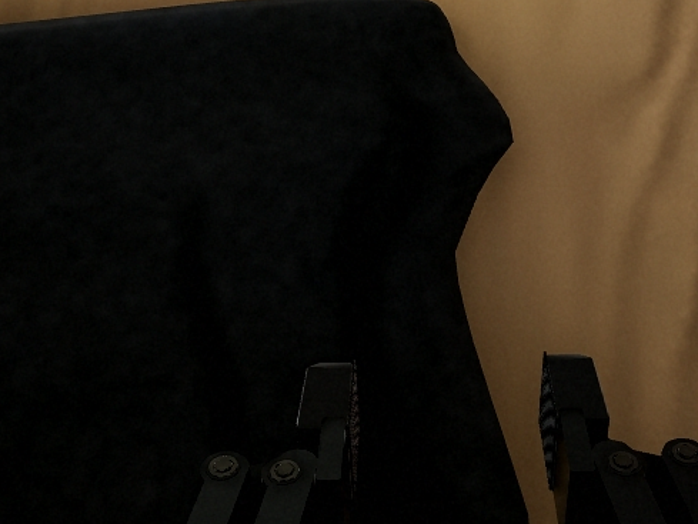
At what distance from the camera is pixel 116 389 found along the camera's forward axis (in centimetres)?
20.3

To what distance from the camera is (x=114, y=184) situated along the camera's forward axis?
223 millimetres

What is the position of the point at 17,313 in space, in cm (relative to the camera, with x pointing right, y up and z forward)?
(-7.1, -1.1, 21.4)

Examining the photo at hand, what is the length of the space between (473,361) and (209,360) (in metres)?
0.055

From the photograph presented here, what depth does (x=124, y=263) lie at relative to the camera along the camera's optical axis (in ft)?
0.705

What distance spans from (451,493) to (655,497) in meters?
0.047

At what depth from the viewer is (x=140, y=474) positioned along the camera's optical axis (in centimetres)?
19.5

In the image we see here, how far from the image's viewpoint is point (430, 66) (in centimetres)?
22.3

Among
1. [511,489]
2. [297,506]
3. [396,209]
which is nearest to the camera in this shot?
[297,506]

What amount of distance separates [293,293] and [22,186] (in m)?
0.071

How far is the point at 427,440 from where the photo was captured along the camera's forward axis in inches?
7.42

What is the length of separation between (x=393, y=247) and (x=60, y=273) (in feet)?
0.241

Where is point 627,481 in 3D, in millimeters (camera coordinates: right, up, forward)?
(42, -33, 144)

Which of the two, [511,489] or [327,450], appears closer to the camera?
[327,450]

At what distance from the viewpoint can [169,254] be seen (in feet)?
0.702

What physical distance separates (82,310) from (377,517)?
7.8 centimetres

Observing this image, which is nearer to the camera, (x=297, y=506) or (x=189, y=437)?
(x=297, y=506)

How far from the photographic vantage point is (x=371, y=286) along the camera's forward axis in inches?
8.00

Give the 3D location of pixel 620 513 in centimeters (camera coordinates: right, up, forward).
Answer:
(4.0, -3.7, 13.9)

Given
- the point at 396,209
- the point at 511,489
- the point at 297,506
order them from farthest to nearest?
the point at 396,209 > the point at 511,489 > the point at 297,506

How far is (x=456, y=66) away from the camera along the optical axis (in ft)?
0.732

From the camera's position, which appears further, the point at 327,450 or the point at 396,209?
the point at 396,209

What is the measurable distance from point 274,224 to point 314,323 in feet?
0.083
